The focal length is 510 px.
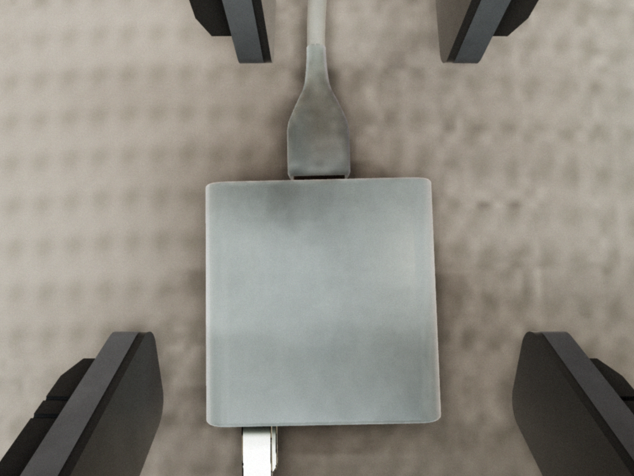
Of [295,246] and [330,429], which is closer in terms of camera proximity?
[295,246]

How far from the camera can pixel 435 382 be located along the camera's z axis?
104 millimetres

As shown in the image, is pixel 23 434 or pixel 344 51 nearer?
pixel 23 434

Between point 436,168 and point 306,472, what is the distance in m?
0.09

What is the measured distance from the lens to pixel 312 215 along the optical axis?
4.17 inches

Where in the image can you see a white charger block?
(314,274)

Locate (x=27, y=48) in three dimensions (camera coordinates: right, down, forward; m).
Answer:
(-0.079, -0.052, 0.138)

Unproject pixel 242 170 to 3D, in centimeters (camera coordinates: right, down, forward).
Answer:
(-2.0, -1.8, 13.5)

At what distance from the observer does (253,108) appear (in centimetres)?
13.6

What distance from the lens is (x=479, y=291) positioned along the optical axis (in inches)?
5.21

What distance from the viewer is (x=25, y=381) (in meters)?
0.13

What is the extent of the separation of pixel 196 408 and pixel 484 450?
2.92 inches

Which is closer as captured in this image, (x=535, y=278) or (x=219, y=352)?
(x=219, y=352)

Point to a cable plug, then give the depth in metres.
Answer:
(319, 134), 0.117 metres

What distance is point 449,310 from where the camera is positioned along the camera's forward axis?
0.433 ft

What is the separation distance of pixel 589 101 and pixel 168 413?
138 mm

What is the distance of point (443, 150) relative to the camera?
0.14m

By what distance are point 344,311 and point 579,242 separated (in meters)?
0.07

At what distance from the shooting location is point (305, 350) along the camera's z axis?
104 mm
